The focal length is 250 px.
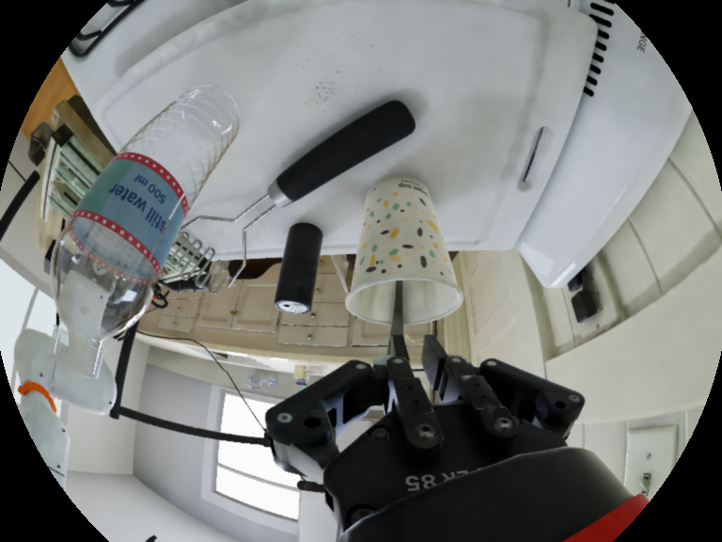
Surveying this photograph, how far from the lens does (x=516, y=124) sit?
0.15 m

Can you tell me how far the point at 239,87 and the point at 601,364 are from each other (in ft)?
1.40

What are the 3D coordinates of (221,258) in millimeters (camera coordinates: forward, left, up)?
(340, 208, 19)

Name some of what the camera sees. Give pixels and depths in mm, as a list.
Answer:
- wall plug [587,310]: 206 mm
- clear plastic water bottle [107,247]: 65 mm
- potato masher [393,116]: 148 mm
- patterned white cup [401,214]: 181 mm

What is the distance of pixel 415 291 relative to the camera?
226 mm

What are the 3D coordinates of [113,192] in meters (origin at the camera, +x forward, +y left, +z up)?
(0.069, 0.108, 0.034)

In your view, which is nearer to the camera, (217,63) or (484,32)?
(484,32)

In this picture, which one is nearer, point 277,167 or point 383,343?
point 277,167

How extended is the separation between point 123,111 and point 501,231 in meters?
0.42

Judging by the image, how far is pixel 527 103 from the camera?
0.14 meters

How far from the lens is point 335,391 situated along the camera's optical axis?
3.63 inches

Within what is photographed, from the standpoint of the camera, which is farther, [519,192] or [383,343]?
[383,343]

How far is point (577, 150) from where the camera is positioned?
149 millimetres

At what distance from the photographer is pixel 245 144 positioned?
183 millimetres

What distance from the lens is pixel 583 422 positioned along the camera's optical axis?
183mm

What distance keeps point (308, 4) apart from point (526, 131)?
186 millimetres

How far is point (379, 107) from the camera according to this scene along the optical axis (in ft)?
0.49

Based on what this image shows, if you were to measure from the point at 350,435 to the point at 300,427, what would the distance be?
163.3 cm
